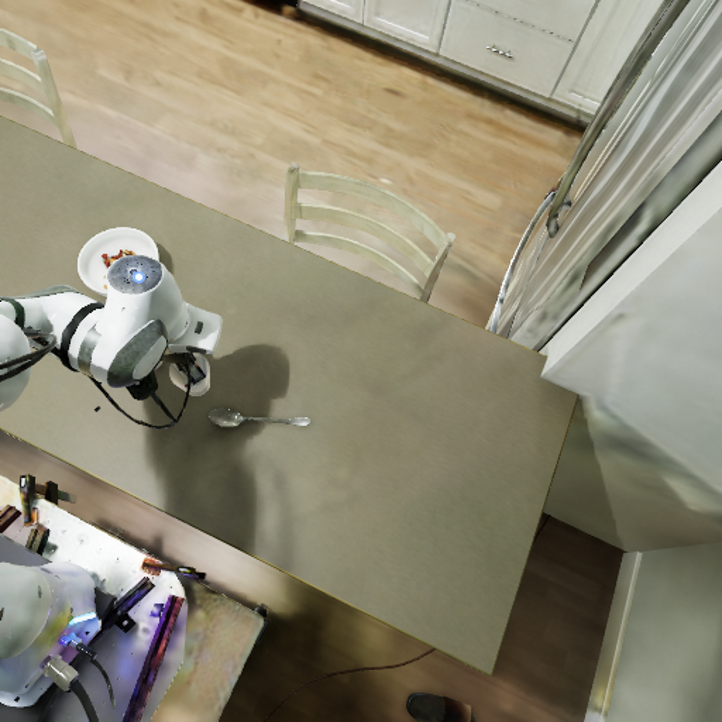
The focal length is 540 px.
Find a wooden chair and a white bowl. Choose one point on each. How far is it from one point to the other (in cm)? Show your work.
Wooden chair: pixel (320, 179), depth ≈ 135.3 cm
White bowl: pixel (96, 271), depth ≈ 116.8 cm
Offset across the image ≈ 53.8 cm
Depth offset = 135.3 - 116.8 = 18.5 cm
Straight-line distance = sqrt(offset across the image^2 + depth offset^2) = sqrt(53.8^2 + 18.5^2) = 56.9 cm
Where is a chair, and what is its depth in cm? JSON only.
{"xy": [19, 72], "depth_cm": 153.1}
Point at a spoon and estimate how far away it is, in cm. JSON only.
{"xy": [227, 416], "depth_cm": 109.1}
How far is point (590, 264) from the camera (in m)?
1.04
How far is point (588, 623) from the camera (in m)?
1.86
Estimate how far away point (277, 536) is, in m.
1.01
